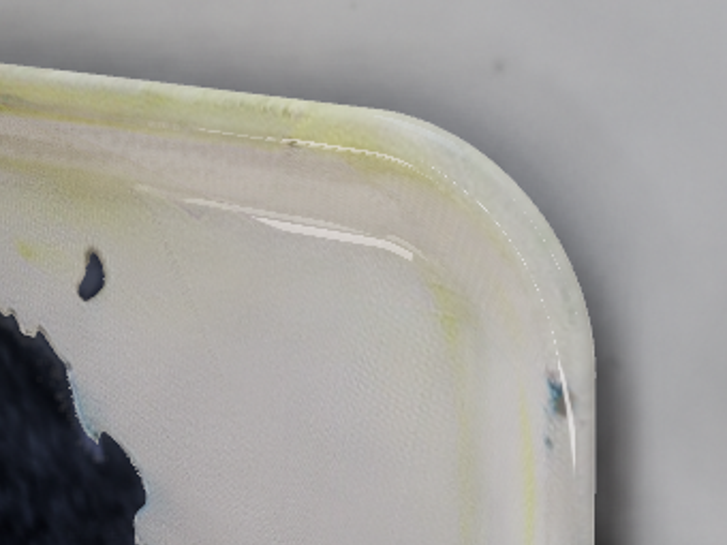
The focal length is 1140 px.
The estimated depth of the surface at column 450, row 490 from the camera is 14.9 cm.
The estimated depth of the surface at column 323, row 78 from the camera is 14.2 cm.
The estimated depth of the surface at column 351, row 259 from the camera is 14.6 cm.
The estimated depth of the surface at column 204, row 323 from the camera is 16.5 cm.
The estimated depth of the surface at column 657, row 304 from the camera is 12.5 cm.
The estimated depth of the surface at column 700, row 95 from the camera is 11.5 cm.
